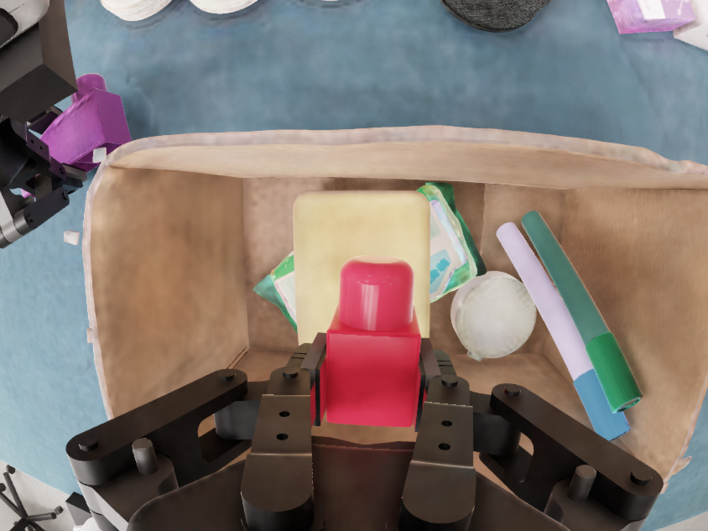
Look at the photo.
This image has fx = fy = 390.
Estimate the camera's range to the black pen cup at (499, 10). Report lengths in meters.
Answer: 0.186 meters
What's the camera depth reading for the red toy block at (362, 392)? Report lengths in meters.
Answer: 0.131 meters
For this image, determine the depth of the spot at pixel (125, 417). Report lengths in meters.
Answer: 0.080 meters
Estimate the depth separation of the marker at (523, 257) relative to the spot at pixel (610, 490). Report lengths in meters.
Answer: 0.157 meters
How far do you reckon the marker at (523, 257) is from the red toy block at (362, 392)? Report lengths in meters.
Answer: 0.139 meters
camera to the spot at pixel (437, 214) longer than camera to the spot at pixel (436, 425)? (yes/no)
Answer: yes
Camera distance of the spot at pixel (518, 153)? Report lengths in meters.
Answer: 0.109 meters
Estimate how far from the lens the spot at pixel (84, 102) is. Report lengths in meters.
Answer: 0.194 meters
